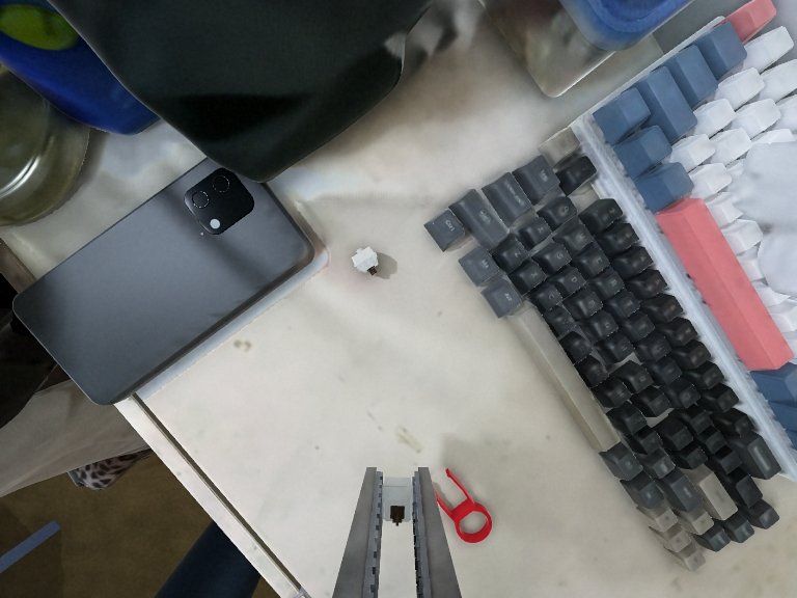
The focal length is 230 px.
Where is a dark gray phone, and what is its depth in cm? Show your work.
Location: (120, 328)
Endpoints: (54, 359), (277, 196)
Size in the image = √((277 − 54)² + (359 − 196)²) = 276 px
True size ≈ 16.3 cm
Depth = focal length × true size ÷ size in the image = 230 × 16.3 ÷ 276 = 13.6 cm
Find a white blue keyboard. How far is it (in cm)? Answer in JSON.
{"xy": [656, 139], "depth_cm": 13.1}
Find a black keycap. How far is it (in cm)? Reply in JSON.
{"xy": [609, 245], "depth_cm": 15.7}
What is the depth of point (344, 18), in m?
0.10
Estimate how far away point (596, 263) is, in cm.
15.5
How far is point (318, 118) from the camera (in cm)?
12.7
